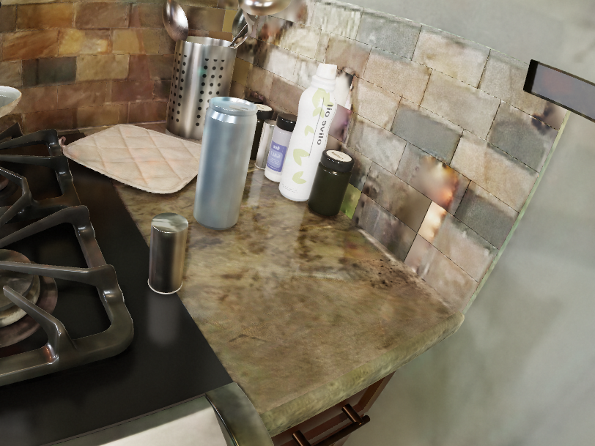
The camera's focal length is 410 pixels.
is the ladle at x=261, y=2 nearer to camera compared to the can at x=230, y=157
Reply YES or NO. NO
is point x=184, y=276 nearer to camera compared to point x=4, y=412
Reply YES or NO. NO
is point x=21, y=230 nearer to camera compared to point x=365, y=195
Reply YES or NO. YES
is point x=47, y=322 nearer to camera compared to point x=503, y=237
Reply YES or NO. YES
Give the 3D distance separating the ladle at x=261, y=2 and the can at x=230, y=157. 28.0 centimetres
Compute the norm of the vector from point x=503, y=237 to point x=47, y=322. 44.7 centimetres
